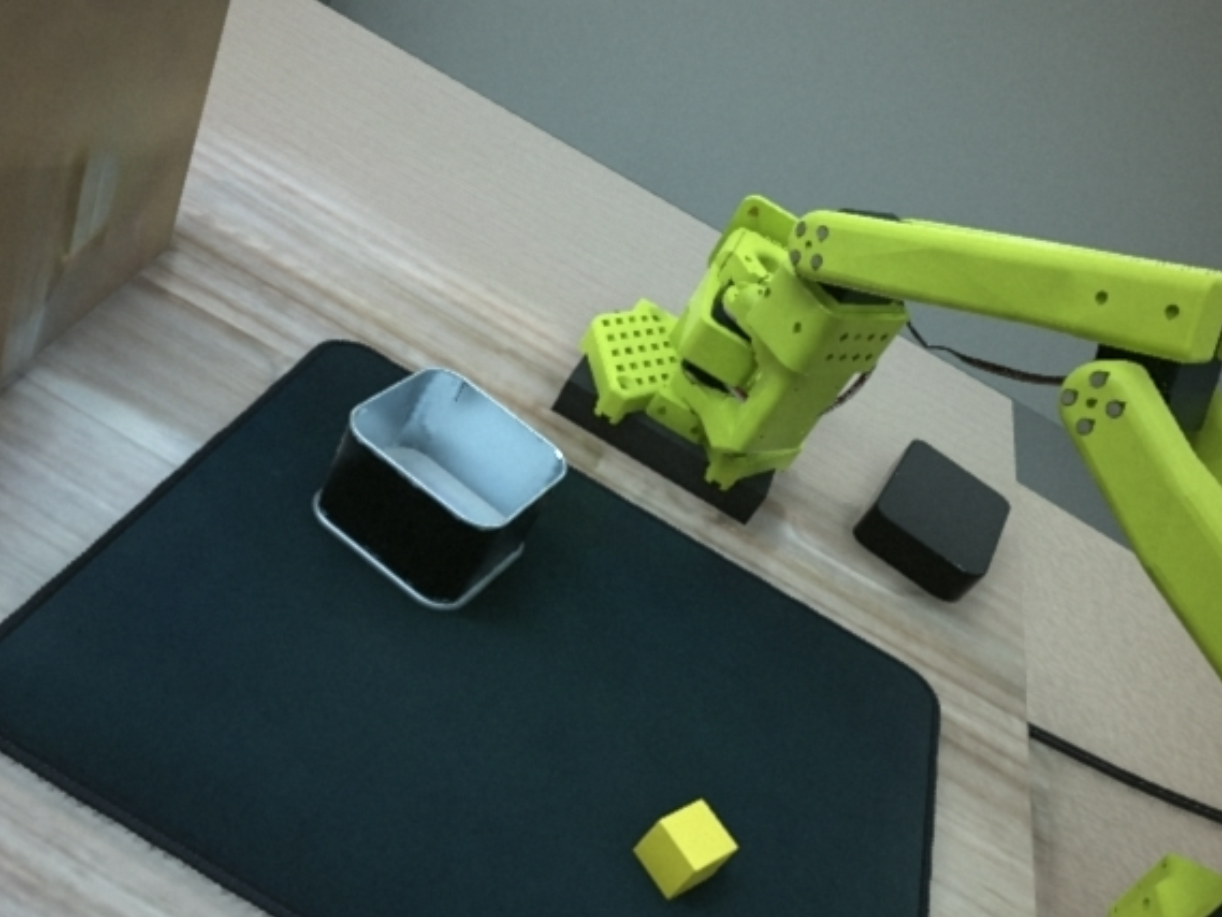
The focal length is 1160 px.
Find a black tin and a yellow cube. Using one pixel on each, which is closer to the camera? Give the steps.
Black tin: at (439, 535), depth ≈ 37.2 cm
Yellow cube: at (684, 860), depth ≈ 33.8 cm
Compare the depths: 33.8 < 37.2
Closer to the camera: yellow cube
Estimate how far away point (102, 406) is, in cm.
40.0
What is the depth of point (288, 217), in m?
0.54
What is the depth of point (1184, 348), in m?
0.33
